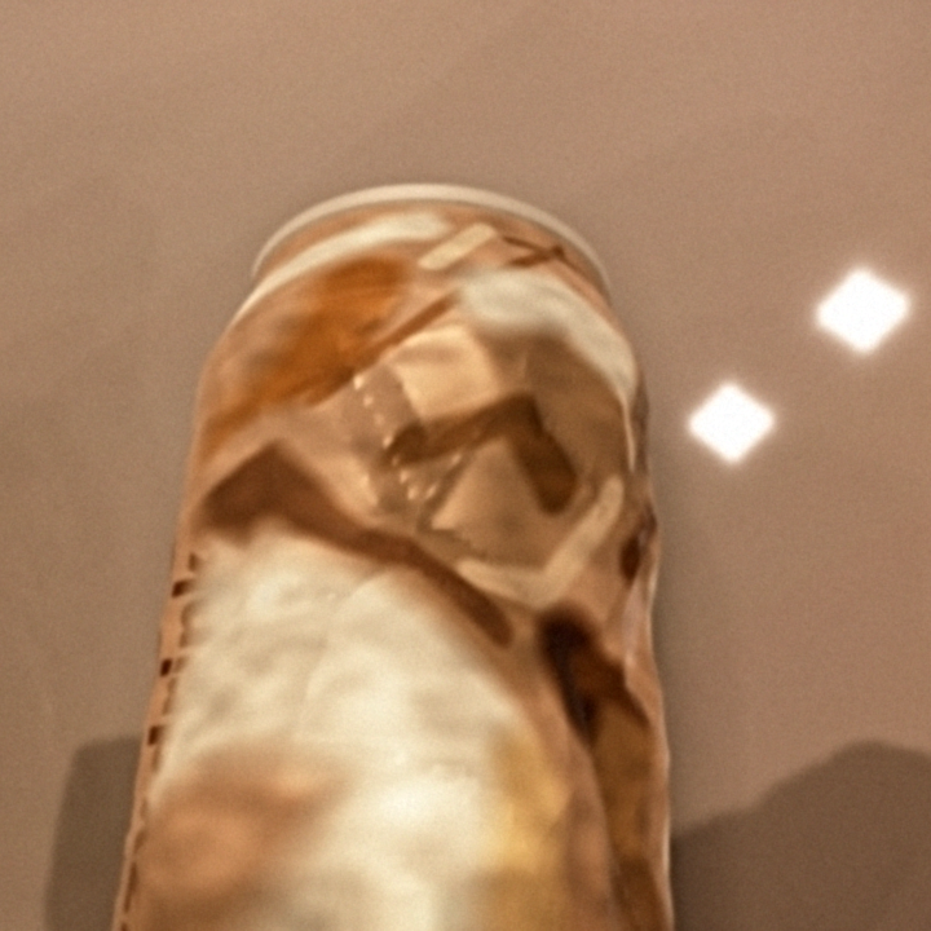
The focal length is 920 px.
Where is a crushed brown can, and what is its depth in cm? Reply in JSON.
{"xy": [385, 592], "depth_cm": 9.5}
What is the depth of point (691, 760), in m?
0.133
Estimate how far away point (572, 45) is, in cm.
19.9
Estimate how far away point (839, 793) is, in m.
0.126
